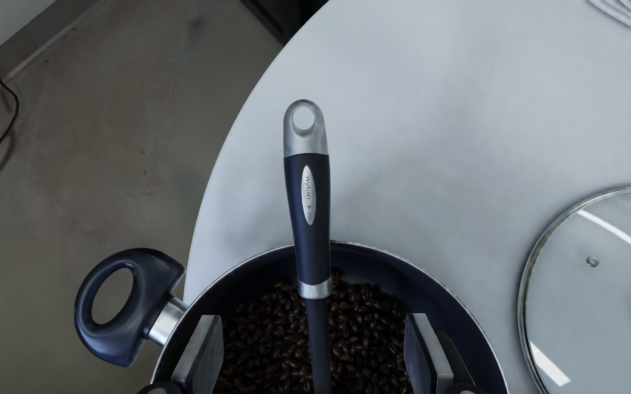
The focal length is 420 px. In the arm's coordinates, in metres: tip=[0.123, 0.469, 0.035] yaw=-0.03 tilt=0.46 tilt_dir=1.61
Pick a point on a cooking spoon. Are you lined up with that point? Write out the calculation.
Cooking spoon: at (301, 187)
Where the gripper would land: (319, 299)
Offset right in the picture: about -0.011 m
Offset up in the picture: about 0.072 m
Picture right, in the arm's axes = (cos(yaw), sin(yaw)) = (cos(-0.03), sin(-0.03)) = (1.000, -0.030)
Picture up, in the arm's axes = (-sin(yaw), cos(yaw)) = (0.030, 1.000)
Move = offset right * picture right + offset up * picture up = -0.011 * (1.000, -0.030) + 0.072 * (0.030, 1.000) = (-0.009, 0.072) m
Goal = tip + move = (0.123, 0.469) + (-0.009, 0.072) = (0.114, 0.541) m
Distance to move = sqrt((-0.009)^2 + 0.072^2) = 0.073 m
Lined up (within 0.02 m)? 0.073 >= 0.02, so no
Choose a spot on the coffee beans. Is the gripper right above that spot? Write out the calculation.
Coffee beans: at (277, 331)
Where the gripper would land: (319, 299)
Offset right in the picture: about -0.039 m
Offset up in the picture: about -0.033 m
Picture right, in the arm's axes = (cos(yaw), sin(yaw)) = (cos(-0.03), sin(-0.03)) = (1.000, -0.030)
Picture up, in the arm's axes = (-sin(yaw), cos(yaw)) = (0.030, 1.000)
Move = offset right * picture right + offset up * picture up = -0.039 * (1.000, -0.030) + (-0.033) * (0.030, 1.000) = (-0.040, -0.032) m
Goal = tip + move = (0.123, 0.469) + (-0.040, -0.032) = (0.083, 0.437) m
Distance to move = sqrt((-0.040)^2 + (-0.032)^2) = 0.051 m
Lined up (within 0.02 m)? 0.051 >= 0.02, so no
